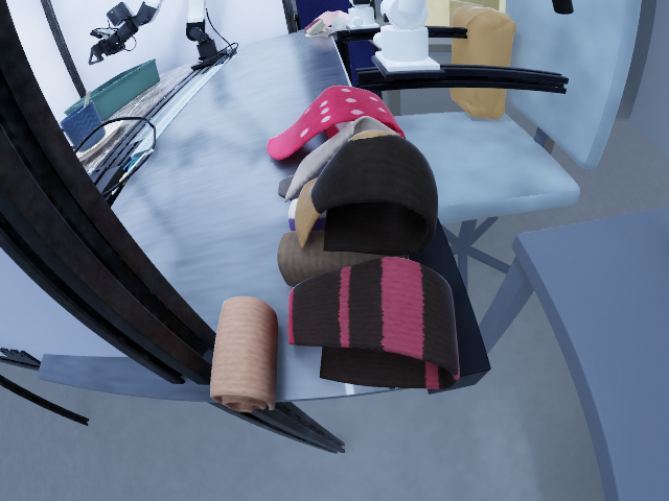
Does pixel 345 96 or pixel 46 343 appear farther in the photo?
pixel 345 96

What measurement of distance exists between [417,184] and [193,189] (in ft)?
0.811

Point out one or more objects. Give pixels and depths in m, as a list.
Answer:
- rolled pinkish-beige sock (250, 386): 0.120 m
- green compartment box (110, 102): 0.635 m

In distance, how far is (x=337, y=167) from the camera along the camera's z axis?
0.425ft

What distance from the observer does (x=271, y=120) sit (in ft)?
1.182

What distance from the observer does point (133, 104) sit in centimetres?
66.6

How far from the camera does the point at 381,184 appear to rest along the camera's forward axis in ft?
0.373

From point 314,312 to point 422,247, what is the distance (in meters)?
0.059

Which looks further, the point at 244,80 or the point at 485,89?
the point at 485,89

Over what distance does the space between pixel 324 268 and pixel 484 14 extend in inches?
33.16

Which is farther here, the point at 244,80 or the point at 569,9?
the point at 244,80

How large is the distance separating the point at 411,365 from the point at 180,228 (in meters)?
0.220

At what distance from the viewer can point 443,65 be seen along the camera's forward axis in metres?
0.369

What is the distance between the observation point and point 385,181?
0.113 m

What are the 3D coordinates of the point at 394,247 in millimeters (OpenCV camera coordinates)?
(30, -1, 149)

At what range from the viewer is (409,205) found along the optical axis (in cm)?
11.4

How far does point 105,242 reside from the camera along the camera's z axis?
3.68 inches

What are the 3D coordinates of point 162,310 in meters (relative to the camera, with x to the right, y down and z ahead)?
(-0.083, 0.029, 0.129)
